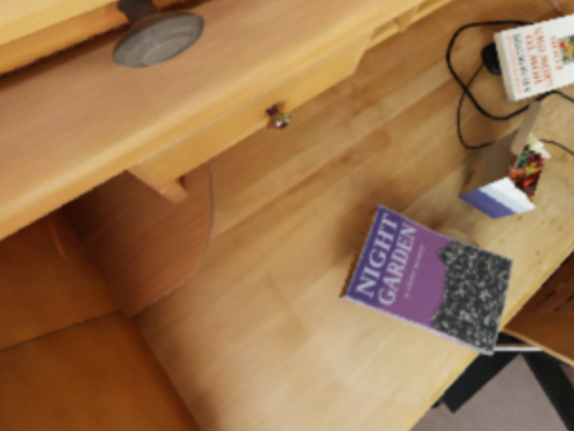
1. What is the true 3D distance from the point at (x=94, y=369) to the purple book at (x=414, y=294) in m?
0.284 m
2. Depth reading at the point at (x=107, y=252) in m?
0.486 m
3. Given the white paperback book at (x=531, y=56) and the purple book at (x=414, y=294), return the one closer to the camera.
the purple book
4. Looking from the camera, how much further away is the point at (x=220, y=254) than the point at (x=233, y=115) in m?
0.215 m
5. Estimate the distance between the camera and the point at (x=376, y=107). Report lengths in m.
0.530 m
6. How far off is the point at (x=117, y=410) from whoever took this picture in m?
0.359 m
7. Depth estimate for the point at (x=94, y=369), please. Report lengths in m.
0.364 m
